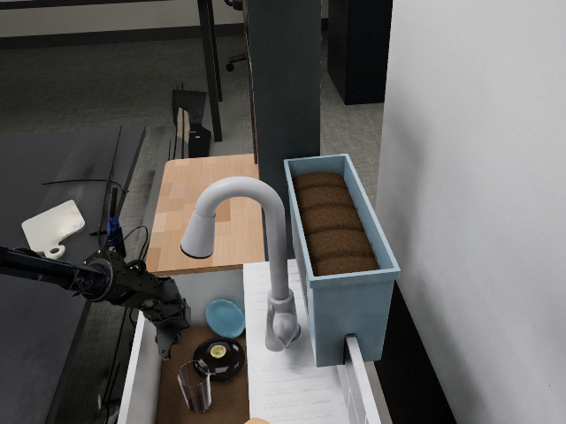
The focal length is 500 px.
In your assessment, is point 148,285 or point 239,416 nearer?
point 148,285

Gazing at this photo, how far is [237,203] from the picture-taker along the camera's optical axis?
965 mm

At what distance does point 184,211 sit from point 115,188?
0.137 m

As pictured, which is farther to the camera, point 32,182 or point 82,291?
point 32,182

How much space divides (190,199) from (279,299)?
419mm

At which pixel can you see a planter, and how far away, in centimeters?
(343, 214), 60.8 centimeters

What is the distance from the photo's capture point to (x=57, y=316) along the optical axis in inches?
30.18

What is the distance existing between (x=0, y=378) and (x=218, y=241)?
37.6cm

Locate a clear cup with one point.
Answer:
(200, 401)

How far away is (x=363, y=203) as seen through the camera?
2.007ft

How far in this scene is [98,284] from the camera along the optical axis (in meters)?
0.515

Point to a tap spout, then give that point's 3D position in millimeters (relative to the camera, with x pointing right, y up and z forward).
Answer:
(206, 203), at (-83, 9, 541)

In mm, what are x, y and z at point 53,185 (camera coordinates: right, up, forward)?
(-508, 58, 1099)

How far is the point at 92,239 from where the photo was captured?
3.046ft

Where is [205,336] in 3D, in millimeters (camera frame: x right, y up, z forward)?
(-135, -216, 863)

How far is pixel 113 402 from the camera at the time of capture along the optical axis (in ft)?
4.221

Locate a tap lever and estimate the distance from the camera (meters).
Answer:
[279, 336], 0.606 meters

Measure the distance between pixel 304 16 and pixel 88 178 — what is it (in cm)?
71.1

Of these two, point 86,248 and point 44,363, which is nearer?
point 44,363

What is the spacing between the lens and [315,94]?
664 mm

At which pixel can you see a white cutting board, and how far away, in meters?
[52, 230], 0.947 meters

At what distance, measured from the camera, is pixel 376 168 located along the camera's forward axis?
2274 mm

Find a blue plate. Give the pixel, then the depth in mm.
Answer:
[225,320], 865 mm
